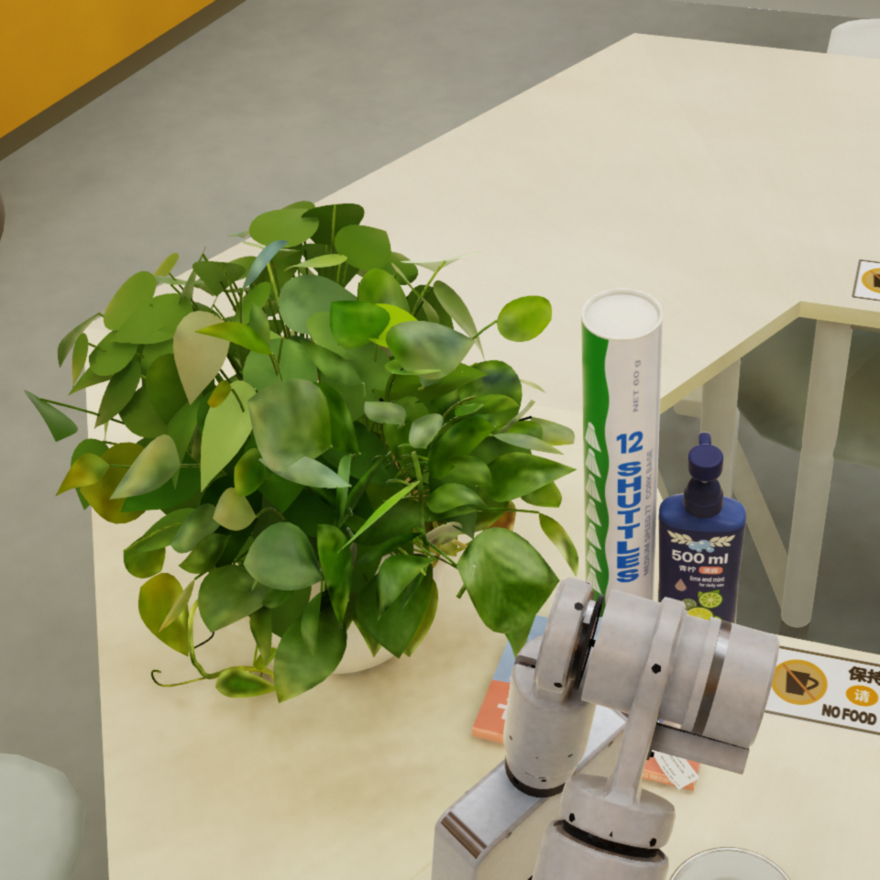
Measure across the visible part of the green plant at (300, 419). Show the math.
True size: about 44.1 cm
Endpoints: (263, 213), (347, 672)
Size in the image = sqrt((347 - 263)^2 + (672 - 213)^2) = 467 px
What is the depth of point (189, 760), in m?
1.42
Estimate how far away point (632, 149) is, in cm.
212.5
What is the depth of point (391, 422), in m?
1.24
